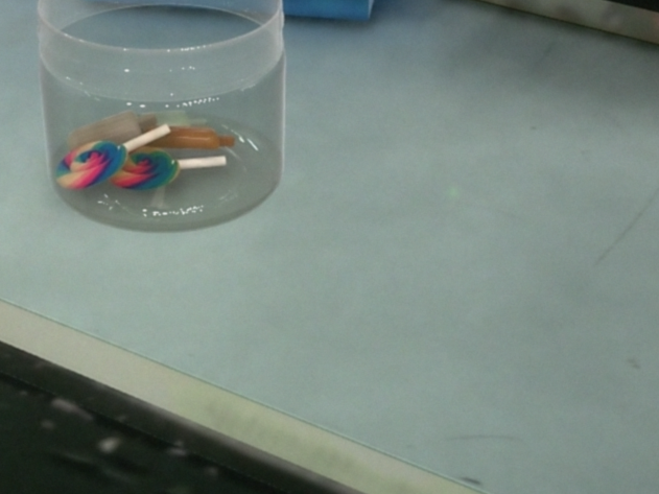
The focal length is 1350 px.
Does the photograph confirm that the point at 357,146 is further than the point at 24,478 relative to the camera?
Yes

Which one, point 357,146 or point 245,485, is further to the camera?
point 357,146

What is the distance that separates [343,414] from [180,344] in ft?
0.181

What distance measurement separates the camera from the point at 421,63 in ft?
1.833

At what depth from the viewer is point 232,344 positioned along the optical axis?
389mm

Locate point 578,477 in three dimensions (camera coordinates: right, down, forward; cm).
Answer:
(6.3, 5.9, 34.6)

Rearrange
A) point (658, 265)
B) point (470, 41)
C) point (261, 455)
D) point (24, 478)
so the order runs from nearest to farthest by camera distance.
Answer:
point (24, 478)
point (261, 455)
point (658, 265)
point (470, 41)

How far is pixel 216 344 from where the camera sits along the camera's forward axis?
0.389 metres

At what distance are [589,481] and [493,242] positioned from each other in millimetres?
114

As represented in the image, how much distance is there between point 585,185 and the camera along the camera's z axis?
0.476 metres

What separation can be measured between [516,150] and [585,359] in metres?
0.126

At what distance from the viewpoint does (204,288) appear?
41.3 centimetres

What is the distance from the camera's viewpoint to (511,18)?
1.975 ft

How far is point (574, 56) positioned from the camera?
0.568 metres

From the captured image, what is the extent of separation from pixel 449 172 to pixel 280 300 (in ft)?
0.330

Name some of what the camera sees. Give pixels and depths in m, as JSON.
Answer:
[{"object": "clear jar", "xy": [158, 68], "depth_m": 0.405}]

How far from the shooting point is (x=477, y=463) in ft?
1.147

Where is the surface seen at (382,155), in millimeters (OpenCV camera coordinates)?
(19, -33, 490)
